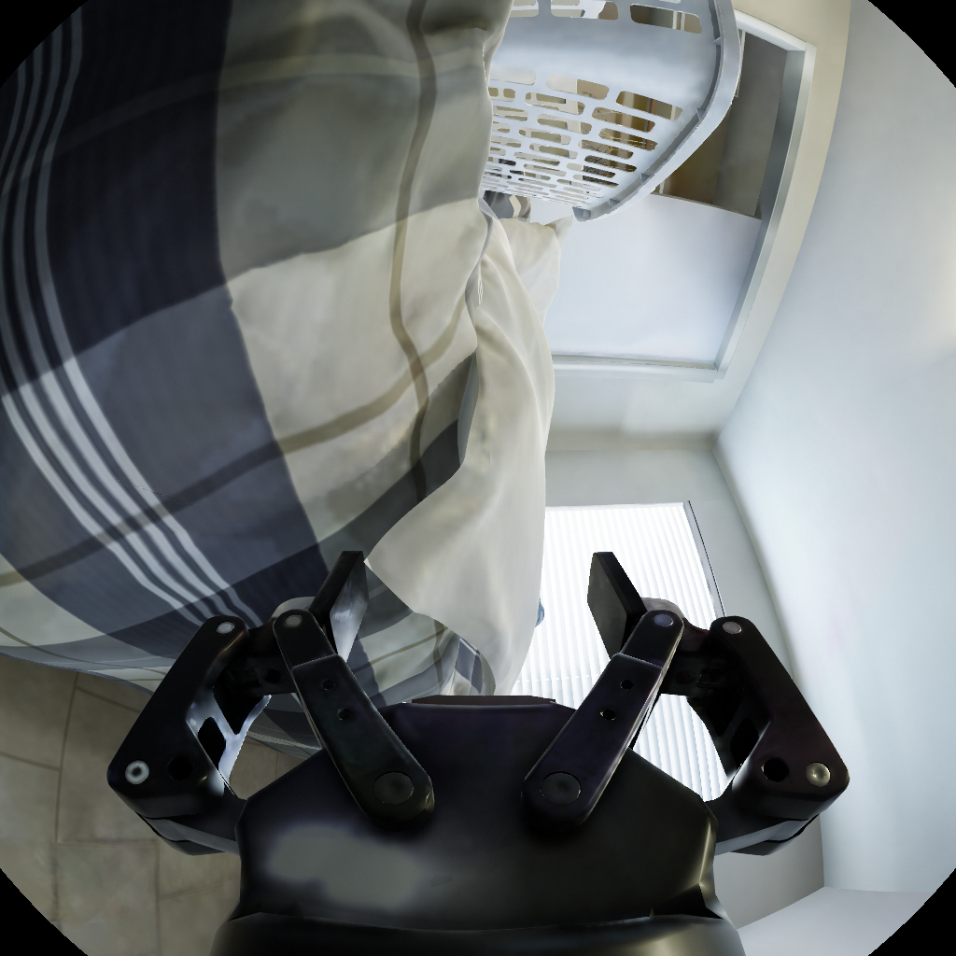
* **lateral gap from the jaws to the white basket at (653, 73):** right: 14.8cm
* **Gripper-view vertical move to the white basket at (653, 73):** up
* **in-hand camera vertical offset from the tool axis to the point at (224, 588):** down: 4.8cm
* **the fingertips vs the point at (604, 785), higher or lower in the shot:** higher
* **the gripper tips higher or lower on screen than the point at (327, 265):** lower
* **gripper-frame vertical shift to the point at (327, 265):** up: 10.8cm
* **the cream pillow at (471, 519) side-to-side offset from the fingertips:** left: 0.3cm
